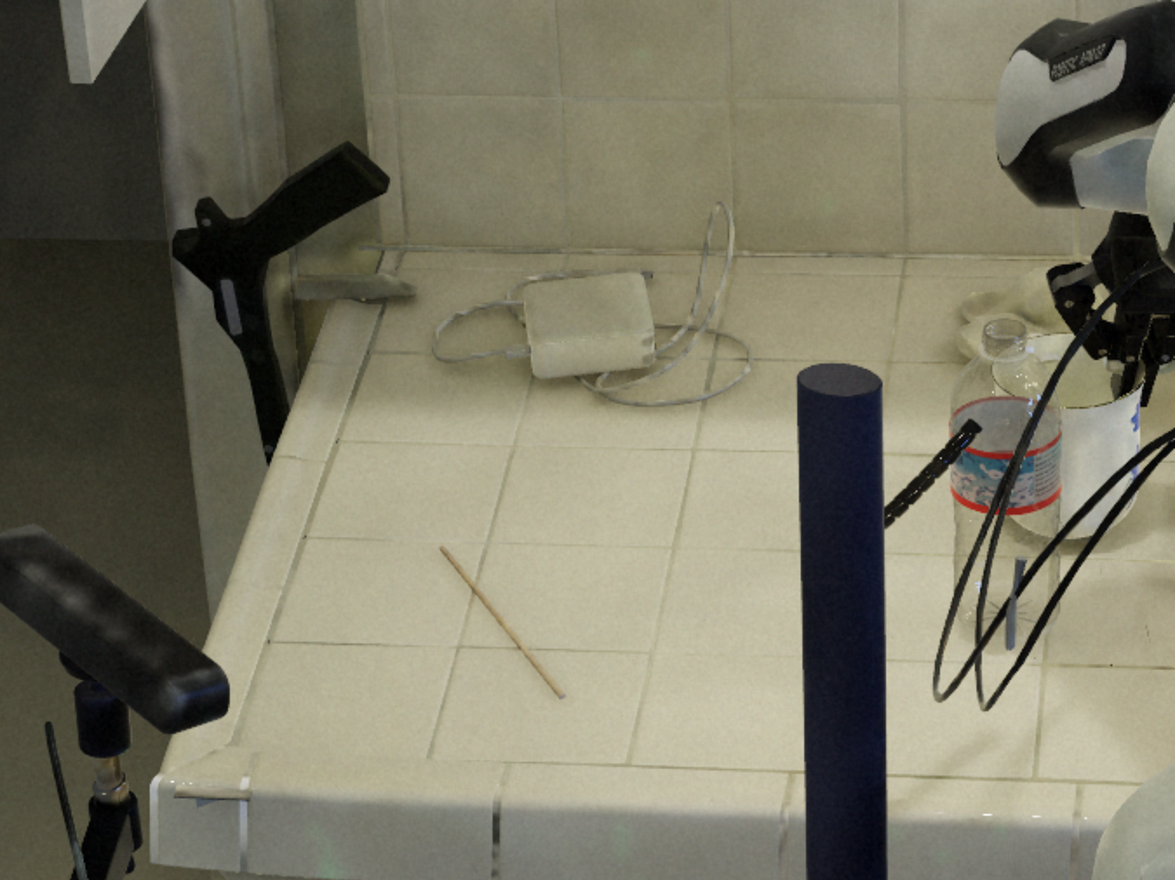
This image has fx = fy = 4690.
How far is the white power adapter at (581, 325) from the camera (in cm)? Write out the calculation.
Physical size ≈ 7.9 cm
Opposite edges: (527, 332), (652, 318)
Size in the image = √((652 − 527)² + (332 − 318)²) = 126 px
Distance = focal length × physical size ÷ size in the image = 4690 × 7.9 ÷ 126 = 294.1 cm
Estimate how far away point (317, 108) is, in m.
3.068
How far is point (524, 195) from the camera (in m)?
3.071
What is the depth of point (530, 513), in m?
2.811
